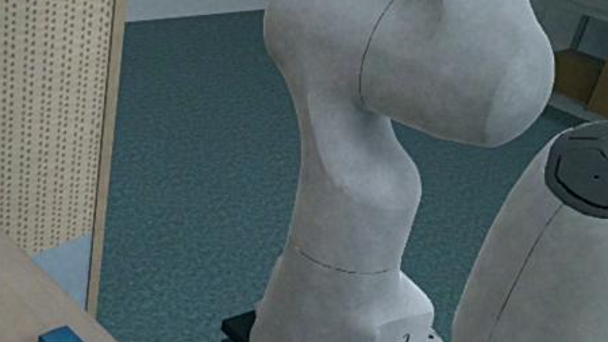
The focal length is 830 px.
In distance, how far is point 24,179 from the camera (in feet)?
5.11

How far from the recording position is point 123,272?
224.4 centimetres

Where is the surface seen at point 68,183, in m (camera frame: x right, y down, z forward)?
(-0.488, 0.023, 1.666)

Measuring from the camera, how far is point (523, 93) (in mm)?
652

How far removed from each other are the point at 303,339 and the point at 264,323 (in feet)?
0.18

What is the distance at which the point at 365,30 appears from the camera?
0.69 metres

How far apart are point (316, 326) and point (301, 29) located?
0.907ft

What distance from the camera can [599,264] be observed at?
273 millimetres

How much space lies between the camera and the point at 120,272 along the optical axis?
2241 mm

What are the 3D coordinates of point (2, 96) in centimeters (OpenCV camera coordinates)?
(-54.0, -13.6, 143.6)

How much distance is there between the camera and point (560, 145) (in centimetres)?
30.5

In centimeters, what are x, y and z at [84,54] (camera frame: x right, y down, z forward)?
(-42.2, -22.4, 156.8)

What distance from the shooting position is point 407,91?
67.7cm

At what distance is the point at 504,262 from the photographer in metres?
0.30
